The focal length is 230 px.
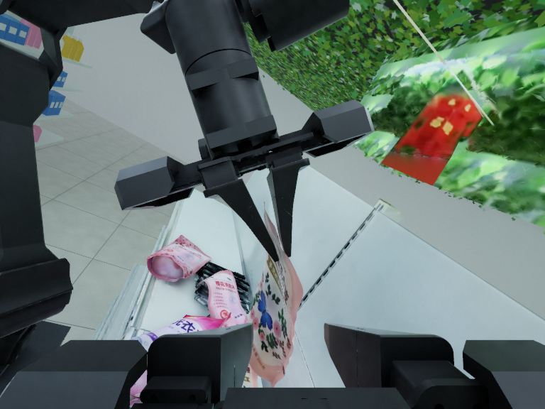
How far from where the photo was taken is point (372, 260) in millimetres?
414

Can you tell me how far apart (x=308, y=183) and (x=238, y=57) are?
1.929ft

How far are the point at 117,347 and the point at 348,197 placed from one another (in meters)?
0.523

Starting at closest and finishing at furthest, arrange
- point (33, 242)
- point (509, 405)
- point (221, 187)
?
point (509, 405), point (221, 187), point (33, 242)

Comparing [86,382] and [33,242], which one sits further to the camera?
[33,242]

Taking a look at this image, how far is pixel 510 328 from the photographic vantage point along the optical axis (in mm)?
240

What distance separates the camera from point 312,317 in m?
0.470

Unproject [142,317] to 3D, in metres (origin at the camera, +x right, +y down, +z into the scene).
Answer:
(-0.267, 0.230, 0.474)

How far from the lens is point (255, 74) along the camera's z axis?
16.3 centimetres

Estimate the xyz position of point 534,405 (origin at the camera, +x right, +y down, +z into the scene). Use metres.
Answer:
(0.072, 0.055, 0.064)

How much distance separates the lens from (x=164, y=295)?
54.5 centimetres

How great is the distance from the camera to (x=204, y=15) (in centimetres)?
15.6

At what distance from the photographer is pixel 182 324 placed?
44.9cm

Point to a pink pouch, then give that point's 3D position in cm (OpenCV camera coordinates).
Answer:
[186, 253], at (-25.1, 14.3, 68.0)

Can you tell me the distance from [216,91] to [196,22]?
0.048 m

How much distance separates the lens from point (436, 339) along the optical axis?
9.2cm

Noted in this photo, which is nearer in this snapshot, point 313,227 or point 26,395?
point 26,395

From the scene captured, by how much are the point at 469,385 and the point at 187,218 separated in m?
0.949
